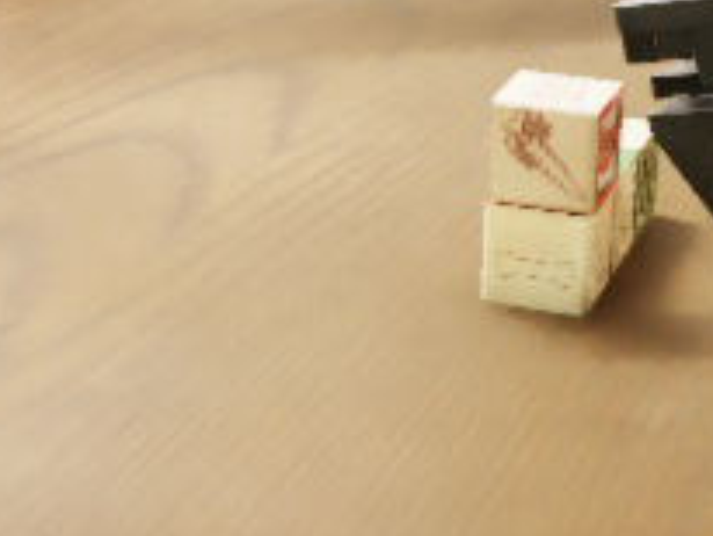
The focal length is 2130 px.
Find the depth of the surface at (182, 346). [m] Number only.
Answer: 0.562
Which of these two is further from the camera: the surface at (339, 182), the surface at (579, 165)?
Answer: surface at (339, 182)
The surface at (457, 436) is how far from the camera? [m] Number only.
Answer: 0.515
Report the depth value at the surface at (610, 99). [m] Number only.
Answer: 0.569
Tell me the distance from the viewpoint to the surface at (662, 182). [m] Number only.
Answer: 0.689
